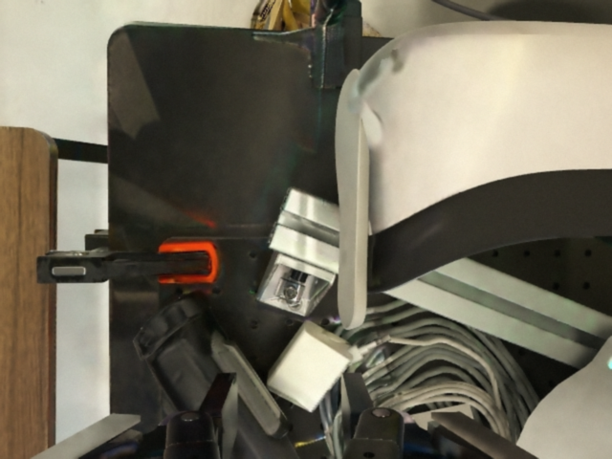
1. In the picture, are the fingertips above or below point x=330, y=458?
above
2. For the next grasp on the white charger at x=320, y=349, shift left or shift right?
right
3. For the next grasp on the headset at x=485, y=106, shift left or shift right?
right
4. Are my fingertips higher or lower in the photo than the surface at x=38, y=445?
higher
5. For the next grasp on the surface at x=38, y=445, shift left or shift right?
left
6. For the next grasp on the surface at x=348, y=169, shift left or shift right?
right
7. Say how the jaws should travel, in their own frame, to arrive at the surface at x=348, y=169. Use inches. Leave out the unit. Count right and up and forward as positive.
[1.0, 3.5, 2.0]
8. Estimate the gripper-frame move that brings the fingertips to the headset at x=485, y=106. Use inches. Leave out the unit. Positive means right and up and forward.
[2.8, 4.3, 0.3]
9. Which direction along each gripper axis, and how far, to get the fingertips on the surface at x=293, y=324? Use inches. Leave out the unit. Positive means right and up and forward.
[-0.2, -0.5, 6.4]
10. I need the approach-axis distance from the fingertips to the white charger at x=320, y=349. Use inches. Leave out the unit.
5.1
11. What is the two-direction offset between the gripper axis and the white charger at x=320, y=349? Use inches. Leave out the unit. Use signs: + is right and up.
[0.6, -0.8]
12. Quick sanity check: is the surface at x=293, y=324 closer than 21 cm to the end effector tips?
yes
